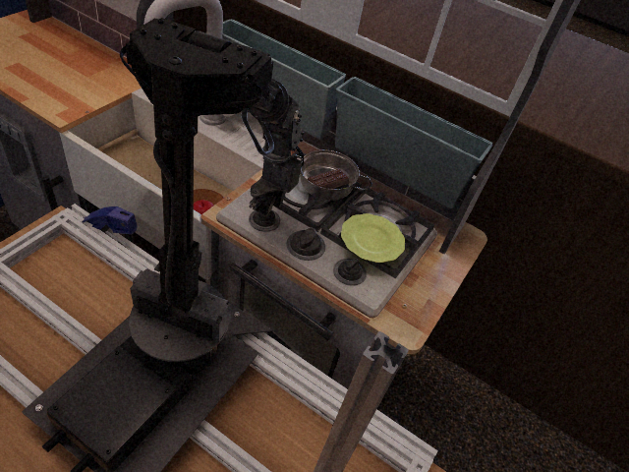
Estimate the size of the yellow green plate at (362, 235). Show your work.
Actual span ≈ 9.6 cm
Edges: (342, 230), (404, 245)
Span in the image = √((404 - 342)² + (245 - 230)²) = 64 px
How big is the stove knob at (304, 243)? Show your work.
Actual span ≈ 4.8 cm
Edges: (290, 247), (321, 239)
Span in the image = √((321 - 290)² + (247 - 239)²) = 32 px
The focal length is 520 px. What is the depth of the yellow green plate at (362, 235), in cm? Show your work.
Distance from the camera = focal length × actual span / span in the image = 520 × 9.6 / 64 = 78.0 cm
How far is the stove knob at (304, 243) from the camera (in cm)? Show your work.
Distance from the camera = focal length × actual span / span in the image = 520 × 4.8 / 32 = 78.0 cm
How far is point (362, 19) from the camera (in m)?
1.032
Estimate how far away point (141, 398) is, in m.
0.541
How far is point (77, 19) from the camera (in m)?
1.100
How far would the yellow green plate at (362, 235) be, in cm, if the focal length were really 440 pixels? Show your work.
Distance from the camera = focal length × actual span / span in the image = 440 × 9.6 / 64 = 66.0 cm
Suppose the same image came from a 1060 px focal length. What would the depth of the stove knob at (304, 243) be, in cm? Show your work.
Distance from the camera = focal length × actual span / span in the image = 1060 × 4.8 / 32 = 159.0 cm
